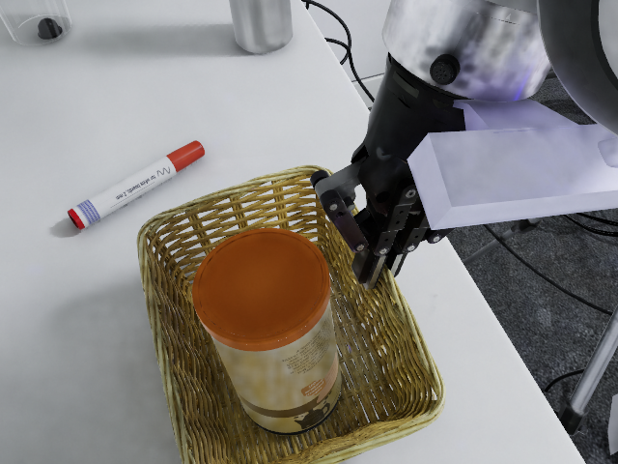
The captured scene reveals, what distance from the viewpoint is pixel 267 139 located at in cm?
66.3

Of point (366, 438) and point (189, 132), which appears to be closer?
point (366, 438)

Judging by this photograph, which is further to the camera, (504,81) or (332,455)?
(332,455)

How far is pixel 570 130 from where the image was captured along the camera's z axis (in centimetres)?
29.1

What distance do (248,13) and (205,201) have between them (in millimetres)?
313

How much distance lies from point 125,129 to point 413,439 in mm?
444

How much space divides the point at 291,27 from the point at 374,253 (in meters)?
0.431

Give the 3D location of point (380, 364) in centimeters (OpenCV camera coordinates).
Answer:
(5.2, 9.6, 45.8)

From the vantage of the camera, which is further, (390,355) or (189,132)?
(189,132)

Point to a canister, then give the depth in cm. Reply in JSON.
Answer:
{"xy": [257, 305], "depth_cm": 34.1}

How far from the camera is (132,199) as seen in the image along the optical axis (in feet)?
2.010

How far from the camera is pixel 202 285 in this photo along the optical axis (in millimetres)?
353

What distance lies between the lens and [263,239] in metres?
0.369

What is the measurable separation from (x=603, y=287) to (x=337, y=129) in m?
1.176

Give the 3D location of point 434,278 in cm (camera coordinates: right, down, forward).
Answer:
(10.7, 4.0, 53.7)

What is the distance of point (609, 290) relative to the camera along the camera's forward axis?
5.132 feet

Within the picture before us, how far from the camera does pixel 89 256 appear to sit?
0.578 meters

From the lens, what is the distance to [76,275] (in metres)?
0.566
